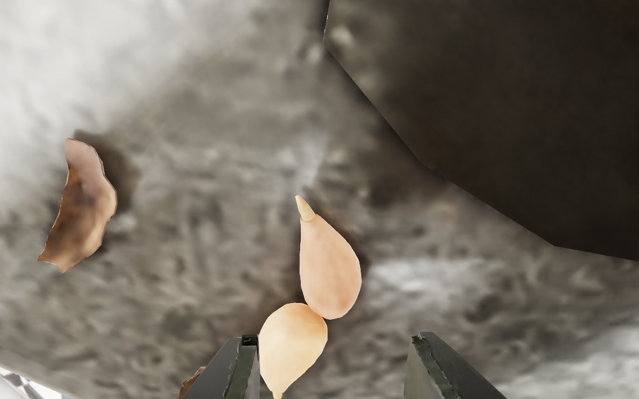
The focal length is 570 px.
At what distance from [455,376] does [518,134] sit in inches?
1.91

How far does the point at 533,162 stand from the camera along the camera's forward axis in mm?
109

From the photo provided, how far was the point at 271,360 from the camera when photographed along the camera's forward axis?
0.123 m

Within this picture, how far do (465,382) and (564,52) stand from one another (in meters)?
0.059

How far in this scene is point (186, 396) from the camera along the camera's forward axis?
7.5 cm

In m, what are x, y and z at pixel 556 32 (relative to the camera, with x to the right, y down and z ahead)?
(0.040, -0.028, 0.096)

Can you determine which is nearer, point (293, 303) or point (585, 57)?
point (585, 57)

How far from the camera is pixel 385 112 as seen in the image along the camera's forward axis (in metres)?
0.104

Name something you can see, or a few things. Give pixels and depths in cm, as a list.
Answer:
- brown peel (80, 207): 11.4 cm
- garlic clove (291, 325): 12.0 cm

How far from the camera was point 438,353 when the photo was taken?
0.290 feet

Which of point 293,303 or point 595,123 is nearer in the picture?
point 595,123

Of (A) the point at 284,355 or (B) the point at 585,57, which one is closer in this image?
(B) the point at 585,57

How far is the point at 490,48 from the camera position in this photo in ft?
0.317

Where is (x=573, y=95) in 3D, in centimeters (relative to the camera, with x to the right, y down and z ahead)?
(4.5, -1.9, 10.2)

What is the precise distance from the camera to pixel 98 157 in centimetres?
10.6

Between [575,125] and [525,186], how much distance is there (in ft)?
0.048

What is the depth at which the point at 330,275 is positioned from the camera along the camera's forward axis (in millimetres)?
112
